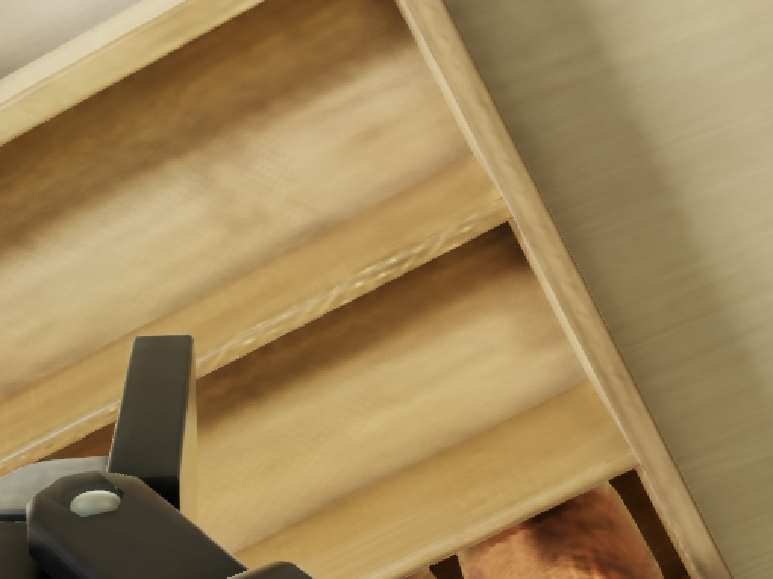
Distance from the end of the fingers to point (37, 411), please.
[a] 15.1 cm
[b] 25.2 cm
a
Distance from the end of the fingers to point (487, 129), please.
[a] 1.5 cm
[b] 2.8 cm
[c] 5.2 cm
[d] 9.6 cm
d
